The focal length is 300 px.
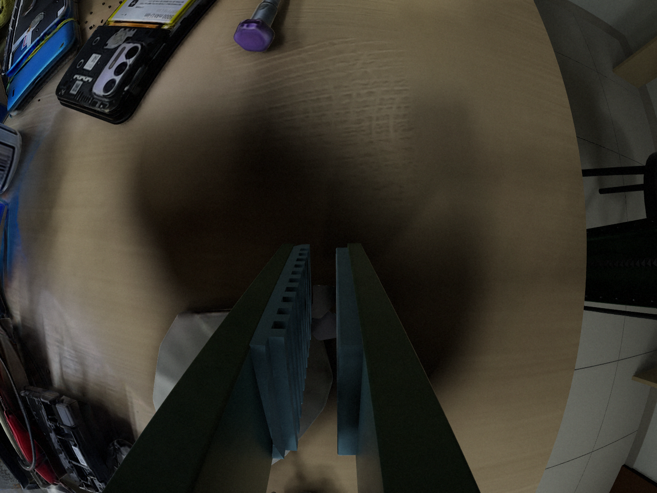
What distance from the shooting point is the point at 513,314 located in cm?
10.8

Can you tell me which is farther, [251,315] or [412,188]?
[412,188]

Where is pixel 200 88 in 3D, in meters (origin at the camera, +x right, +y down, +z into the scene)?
(-0.058, -0.072, 0.116)

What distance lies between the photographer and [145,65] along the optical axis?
0.11m

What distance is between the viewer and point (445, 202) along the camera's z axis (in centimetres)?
11.1

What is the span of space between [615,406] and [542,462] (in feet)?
5.16

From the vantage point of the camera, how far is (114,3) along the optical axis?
12.3cm

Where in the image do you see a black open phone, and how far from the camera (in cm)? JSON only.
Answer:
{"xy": [165, 16], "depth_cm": 11.1}

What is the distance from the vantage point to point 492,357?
107 millimetres

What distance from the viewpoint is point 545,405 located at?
10.4 centimetres

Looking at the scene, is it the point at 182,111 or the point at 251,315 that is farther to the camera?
the point at 182,111

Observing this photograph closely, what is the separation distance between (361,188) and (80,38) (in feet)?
0.70

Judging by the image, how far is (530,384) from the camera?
10.5 cm

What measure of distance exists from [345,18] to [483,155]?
93mm

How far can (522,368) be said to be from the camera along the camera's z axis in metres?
0.11

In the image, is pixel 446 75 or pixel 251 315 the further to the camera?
pixel 446 75

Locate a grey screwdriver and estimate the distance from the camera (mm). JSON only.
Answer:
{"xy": [258, 38], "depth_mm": 106}

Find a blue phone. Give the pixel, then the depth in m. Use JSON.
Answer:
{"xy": [40, 60], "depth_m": 0.111}

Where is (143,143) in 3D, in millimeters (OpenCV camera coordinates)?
(-84, -47, 114)

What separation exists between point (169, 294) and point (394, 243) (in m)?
0.09
